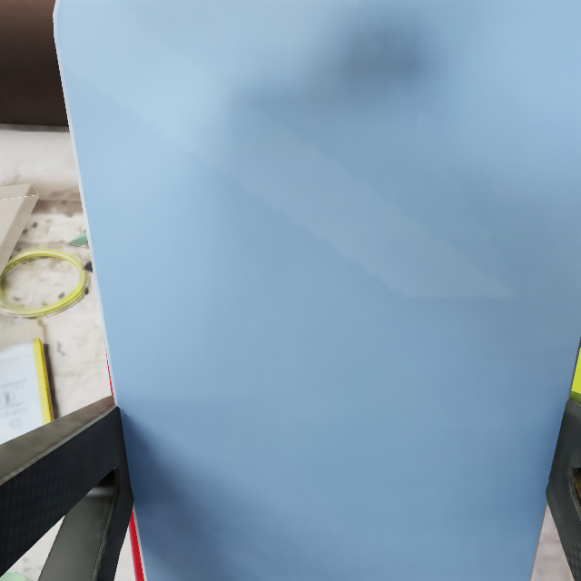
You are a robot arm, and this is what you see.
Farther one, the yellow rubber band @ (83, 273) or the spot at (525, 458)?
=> The yellow rubber band @ (83, 273), I'd say.
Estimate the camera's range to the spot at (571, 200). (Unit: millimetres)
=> Depth: 84 mm.
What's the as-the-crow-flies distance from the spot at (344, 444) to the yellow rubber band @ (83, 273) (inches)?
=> It's about 7.6 in.
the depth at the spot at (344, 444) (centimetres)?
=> That's 10.1 cm.
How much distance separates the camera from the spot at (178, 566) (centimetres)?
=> It's roughly 11.2 cm from the lens.
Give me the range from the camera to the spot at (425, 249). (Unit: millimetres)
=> It's 87 mm away.
